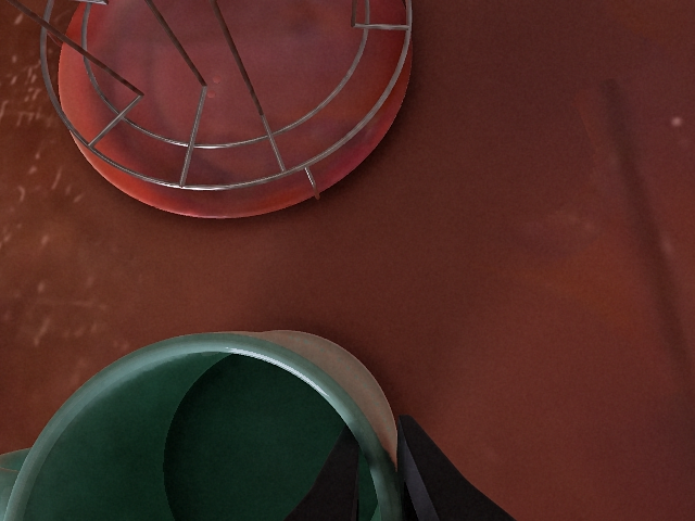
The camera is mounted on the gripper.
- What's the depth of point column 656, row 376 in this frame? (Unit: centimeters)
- Its depth is about 19.3 cm.
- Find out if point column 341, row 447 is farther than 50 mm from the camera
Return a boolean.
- true
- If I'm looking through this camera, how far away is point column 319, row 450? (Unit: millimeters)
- It's roughly 180 mm from the lens.
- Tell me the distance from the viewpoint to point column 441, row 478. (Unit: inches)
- I'd say 2.9 in.
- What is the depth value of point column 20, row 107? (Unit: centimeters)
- Looks like 23.8 cm.
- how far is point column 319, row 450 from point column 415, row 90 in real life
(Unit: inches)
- Roughly 7.2 in in a straight line.
